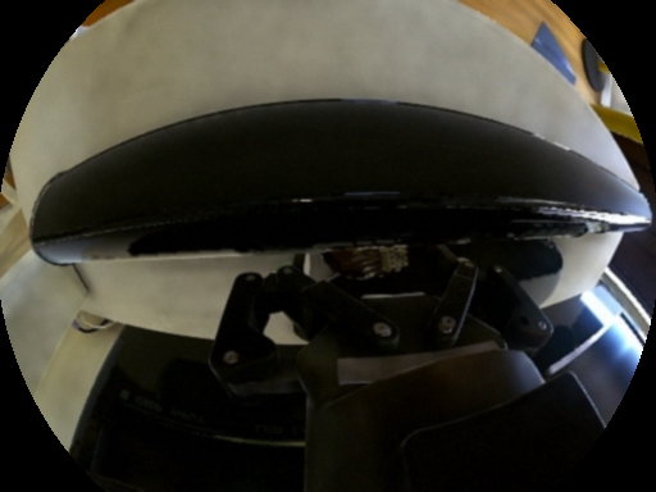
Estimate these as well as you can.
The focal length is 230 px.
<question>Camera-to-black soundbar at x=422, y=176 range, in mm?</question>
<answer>70 mm</answer>
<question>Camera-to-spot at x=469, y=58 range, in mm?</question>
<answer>100 mm</answer>
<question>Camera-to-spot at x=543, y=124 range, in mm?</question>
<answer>121 mm</answer>
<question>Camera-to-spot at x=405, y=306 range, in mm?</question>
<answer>89 mm</answer>
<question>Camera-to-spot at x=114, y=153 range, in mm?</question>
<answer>75 mm</answer>
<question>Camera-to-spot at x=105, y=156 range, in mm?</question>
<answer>75 mm</answer>
